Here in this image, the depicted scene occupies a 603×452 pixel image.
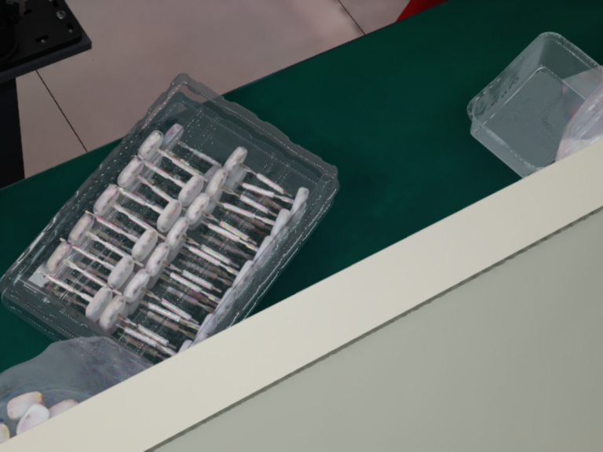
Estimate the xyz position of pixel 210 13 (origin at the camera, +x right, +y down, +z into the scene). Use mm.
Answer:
(-178, -414, 2330)

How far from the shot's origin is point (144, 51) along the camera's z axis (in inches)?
89.01

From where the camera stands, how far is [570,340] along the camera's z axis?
69.4cm

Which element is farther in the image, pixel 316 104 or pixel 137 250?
pixel 316 104

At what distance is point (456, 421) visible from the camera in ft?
2.16

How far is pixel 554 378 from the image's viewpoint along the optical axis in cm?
68.0

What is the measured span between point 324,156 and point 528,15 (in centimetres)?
33.9

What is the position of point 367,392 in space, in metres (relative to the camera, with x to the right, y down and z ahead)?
(0.037, 0.092, 0.659)

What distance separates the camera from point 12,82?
1330 millimetres

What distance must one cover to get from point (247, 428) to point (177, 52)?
1702mm

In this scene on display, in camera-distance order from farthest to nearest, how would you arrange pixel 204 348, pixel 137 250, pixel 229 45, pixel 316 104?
pixel 229 45 > pixel 316 104 > pixel 137 250 > pixel 204 348

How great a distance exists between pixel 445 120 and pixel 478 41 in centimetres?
12.6

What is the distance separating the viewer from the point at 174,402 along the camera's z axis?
2.086ft

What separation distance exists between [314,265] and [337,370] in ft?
1.84

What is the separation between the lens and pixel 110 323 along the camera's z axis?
111.2cm

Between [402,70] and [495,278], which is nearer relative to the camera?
[495,278]

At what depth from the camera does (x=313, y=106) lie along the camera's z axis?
1.32m

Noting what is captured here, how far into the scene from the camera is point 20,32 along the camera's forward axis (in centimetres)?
129.8

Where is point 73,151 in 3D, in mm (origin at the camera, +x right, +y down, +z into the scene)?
(-406, -132, 2127)

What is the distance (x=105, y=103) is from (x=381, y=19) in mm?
586

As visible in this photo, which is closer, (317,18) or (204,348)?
(204,348)

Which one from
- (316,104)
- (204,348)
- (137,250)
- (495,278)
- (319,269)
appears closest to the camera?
(204,348)

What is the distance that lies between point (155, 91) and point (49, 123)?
0.675 ft
